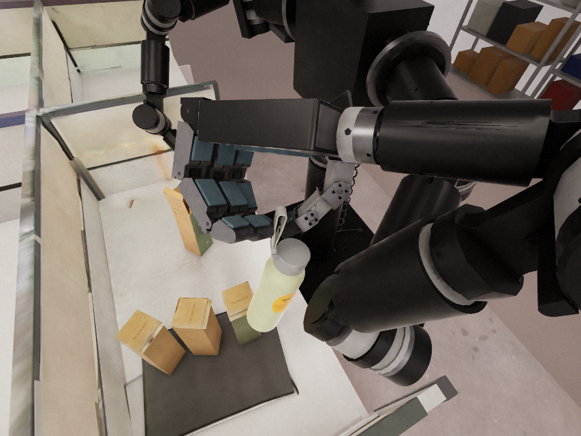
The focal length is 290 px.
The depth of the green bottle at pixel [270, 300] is 42 cm.
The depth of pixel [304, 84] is 84 cm.
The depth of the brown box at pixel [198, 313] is 62 cm.
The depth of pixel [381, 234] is 36 cm.
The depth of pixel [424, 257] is 19 cm.
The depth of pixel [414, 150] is 18 cm.
